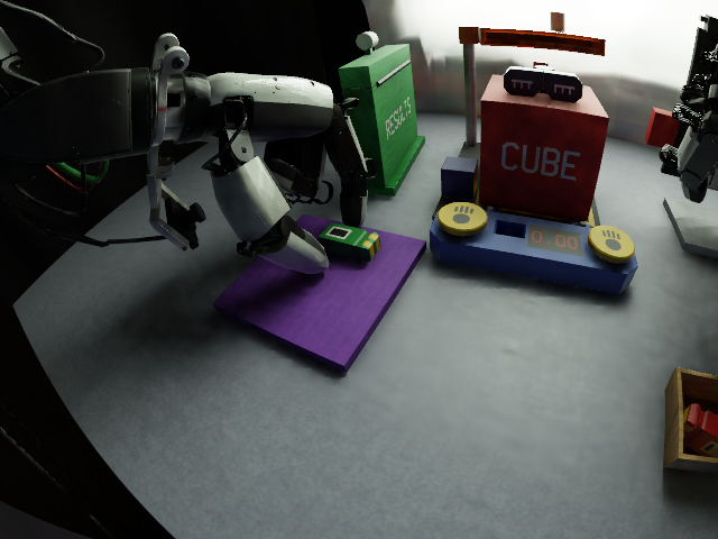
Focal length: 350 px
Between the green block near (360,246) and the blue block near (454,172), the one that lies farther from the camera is the blue block.
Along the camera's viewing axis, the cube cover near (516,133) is 246 mm out.
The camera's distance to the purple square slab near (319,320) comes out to 228 mm.
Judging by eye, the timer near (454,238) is 250 mm from the camera.
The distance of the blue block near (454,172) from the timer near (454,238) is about 80 mm.
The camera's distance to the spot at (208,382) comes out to 212 mm.
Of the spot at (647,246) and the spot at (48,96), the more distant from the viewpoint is the spot at (647,246).
